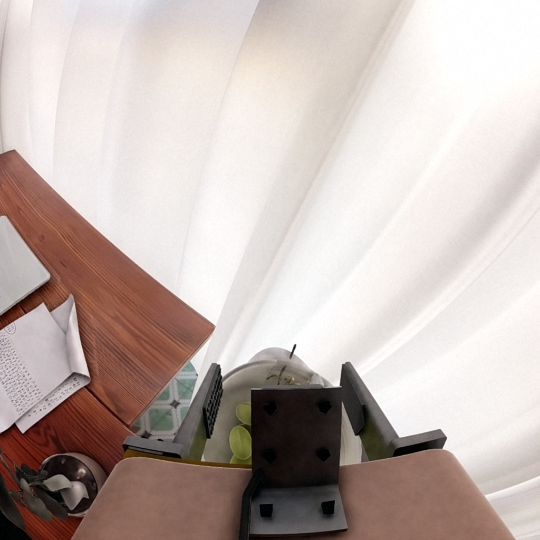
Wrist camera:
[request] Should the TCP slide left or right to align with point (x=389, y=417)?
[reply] right
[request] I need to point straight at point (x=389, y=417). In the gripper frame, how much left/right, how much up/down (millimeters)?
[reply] right: 226, down: 257
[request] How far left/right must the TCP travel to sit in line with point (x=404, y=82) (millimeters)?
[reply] right: 151
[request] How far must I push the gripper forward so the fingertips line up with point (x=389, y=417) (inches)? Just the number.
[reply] 9.2
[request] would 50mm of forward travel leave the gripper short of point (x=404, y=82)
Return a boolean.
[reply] True
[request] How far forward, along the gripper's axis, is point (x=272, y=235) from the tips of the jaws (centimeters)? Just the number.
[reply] 10.3
